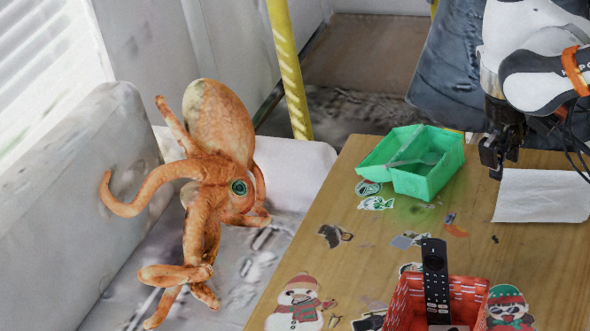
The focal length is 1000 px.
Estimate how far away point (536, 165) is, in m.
1.803
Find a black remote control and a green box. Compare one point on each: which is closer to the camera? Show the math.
Black remote control: pixel (430, 271), depth: about 147.9 cm
Green box: pixel (426, 136), depth: about 186.8 cm
Depths: 147.9 < 186.8
Answer: black remote control
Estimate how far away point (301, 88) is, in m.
3.204
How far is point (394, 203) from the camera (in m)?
1.787
